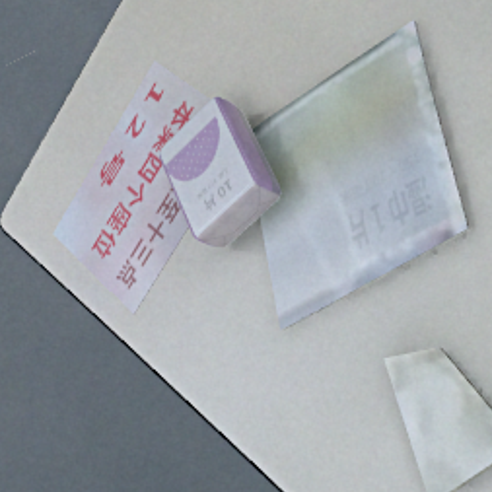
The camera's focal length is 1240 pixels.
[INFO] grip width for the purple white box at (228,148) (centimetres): 5.3
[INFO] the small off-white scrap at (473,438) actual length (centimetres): 6.4
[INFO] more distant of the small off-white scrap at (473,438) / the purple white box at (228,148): purple white box
